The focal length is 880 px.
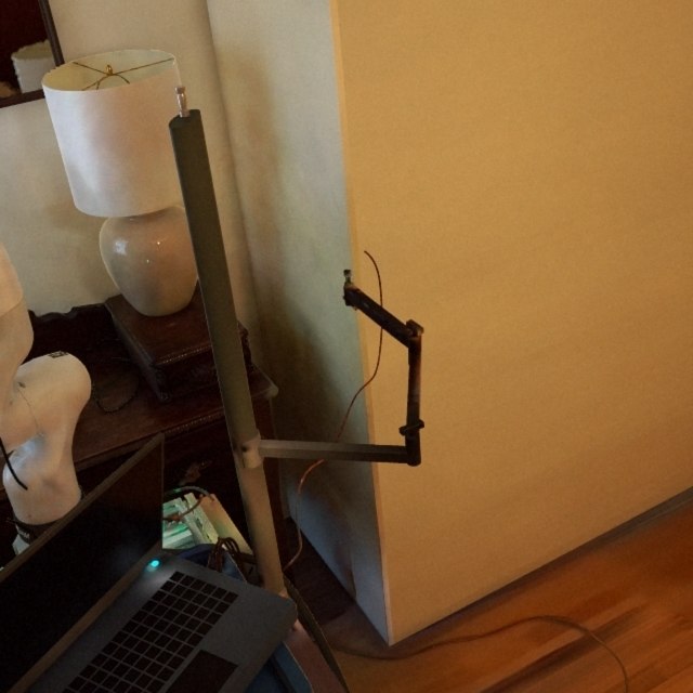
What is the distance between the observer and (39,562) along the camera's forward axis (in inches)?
39.75

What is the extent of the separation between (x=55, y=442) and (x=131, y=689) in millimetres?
454

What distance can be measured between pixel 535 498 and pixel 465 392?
50.5 cm

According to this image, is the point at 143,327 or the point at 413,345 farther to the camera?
the point at 143,327

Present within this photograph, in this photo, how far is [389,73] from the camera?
1657 mm

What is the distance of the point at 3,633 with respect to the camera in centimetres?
100.4

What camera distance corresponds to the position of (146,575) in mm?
1260

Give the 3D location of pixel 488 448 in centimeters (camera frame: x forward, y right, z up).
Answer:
(226.6, 36.9, -26.5)

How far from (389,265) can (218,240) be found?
0.761 meters

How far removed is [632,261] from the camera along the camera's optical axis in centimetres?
224.0

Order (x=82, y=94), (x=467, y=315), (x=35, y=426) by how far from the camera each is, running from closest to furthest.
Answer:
(x=35, y=426)
(x=82, y=94)
(x=467, y=315)

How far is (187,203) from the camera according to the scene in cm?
110.1

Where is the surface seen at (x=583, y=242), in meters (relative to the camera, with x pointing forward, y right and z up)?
(2.120, 0.573, 0.253)

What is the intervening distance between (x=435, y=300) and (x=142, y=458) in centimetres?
98.9

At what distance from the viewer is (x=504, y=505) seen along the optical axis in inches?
94.20

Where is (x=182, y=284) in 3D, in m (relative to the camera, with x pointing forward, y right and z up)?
(2.066, -0.387, 0.147)

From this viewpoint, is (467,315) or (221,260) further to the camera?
(467,315)

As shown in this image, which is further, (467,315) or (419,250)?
(467,315)

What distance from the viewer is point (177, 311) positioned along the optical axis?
2.125m

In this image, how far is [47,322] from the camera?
2174 mm

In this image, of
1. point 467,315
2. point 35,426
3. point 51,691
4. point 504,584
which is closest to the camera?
point 51,691

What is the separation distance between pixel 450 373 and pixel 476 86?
66.8 centimetres

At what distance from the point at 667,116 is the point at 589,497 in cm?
111.6
